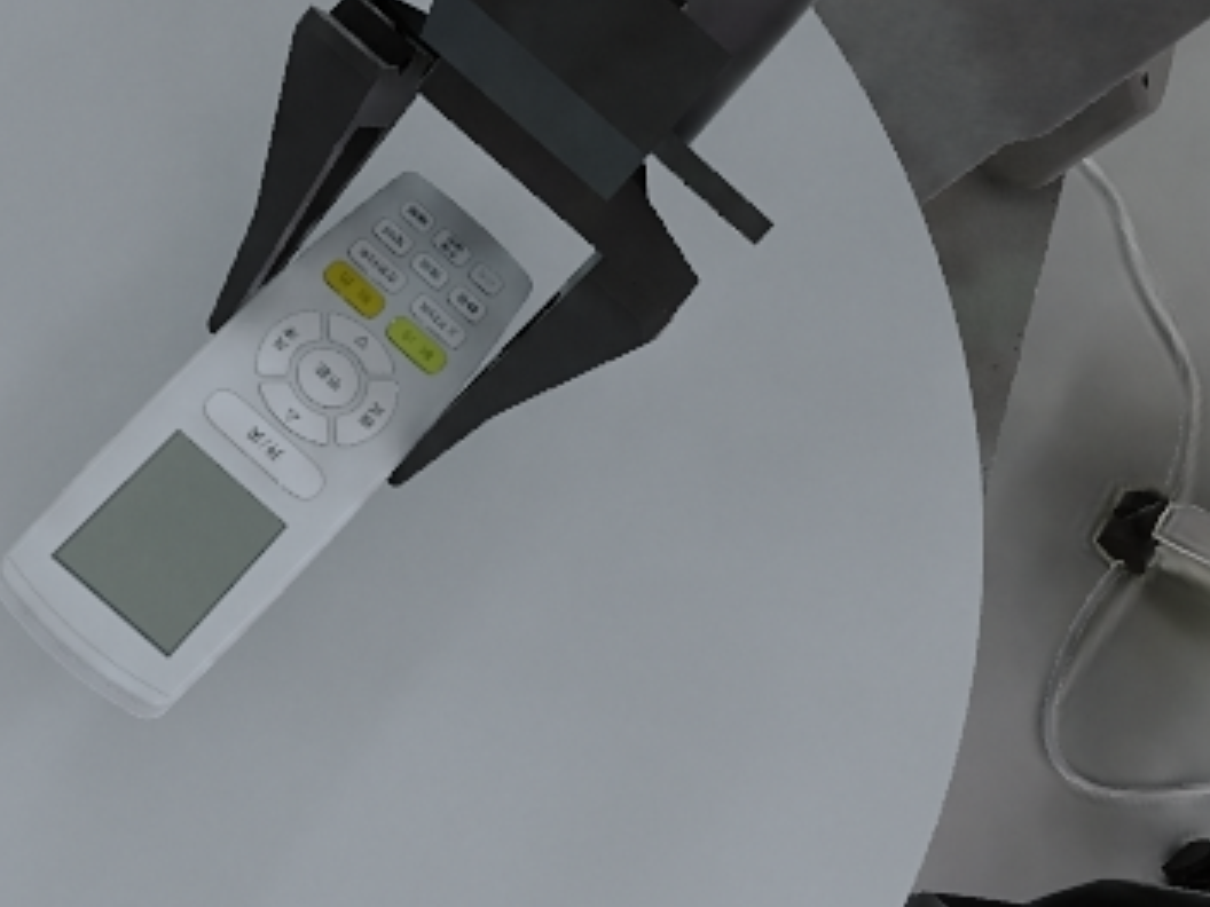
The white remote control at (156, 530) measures 5.0 centimetres across.
